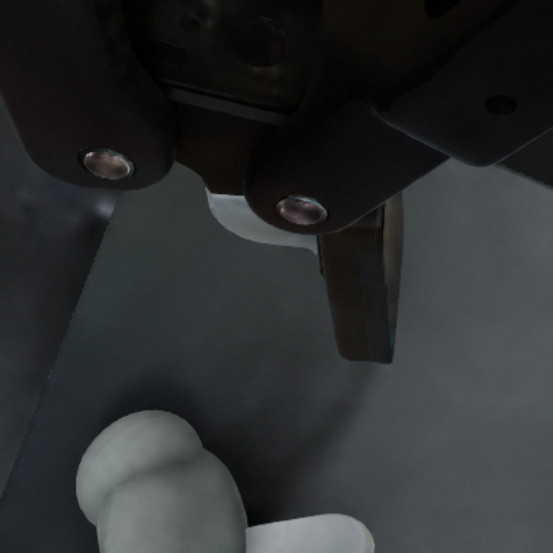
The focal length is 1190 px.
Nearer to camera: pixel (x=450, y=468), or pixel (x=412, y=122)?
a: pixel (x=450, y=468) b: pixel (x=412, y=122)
b
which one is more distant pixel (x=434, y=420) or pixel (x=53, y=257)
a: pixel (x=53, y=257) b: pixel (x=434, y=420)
a
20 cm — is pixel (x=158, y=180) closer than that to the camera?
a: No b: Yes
b
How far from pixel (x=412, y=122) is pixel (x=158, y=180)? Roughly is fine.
3 cm
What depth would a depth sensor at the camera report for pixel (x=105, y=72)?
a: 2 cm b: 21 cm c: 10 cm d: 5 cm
c
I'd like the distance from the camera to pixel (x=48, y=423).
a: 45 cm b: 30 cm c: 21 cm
b
